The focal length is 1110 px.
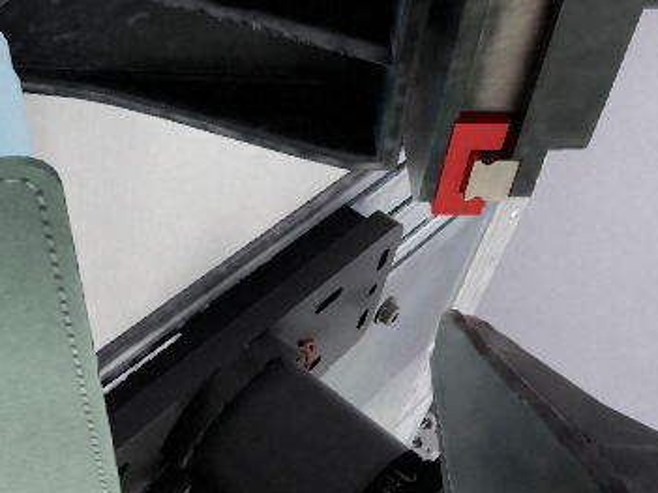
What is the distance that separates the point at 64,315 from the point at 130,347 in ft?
0.62

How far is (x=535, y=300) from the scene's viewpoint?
27.97 inches

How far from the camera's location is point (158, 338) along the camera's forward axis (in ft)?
1.14

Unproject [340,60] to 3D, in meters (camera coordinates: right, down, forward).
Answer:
(0.002, -0.031, 0.190)

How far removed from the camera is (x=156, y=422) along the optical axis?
13.26 inches

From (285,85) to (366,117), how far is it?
1.5 centimetres

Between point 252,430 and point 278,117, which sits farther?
point 252,430

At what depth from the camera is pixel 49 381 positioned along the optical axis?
0.534ft

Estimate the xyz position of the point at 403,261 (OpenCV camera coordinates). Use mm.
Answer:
(34, 7, 519)

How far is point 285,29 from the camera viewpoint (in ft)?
0.56

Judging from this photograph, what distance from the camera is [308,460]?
0.34m

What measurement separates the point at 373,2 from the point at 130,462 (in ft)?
0.67

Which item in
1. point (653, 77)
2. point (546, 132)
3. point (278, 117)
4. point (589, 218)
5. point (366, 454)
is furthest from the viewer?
point (589, 218)

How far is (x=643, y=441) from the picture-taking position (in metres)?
0.10

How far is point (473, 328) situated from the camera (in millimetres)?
139

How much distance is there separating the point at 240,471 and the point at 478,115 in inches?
8.14

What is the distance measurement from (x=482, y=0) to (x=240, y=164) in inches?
7.41

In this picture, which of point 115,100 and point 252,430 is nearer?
point 115,100

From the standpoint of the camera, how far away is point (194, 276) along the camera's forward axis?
13.74 inches

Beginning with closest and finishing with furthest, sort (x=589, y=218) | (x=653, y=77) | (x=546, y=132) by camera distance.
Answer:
(x=546, y=132) < (x=653, y=77) < (x=589, y=218)

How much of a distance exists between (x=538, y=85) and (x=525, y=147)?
0.040 ft

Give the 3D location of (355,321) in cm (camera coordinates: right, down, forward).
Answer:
(1.0, 3.0, 44.6)
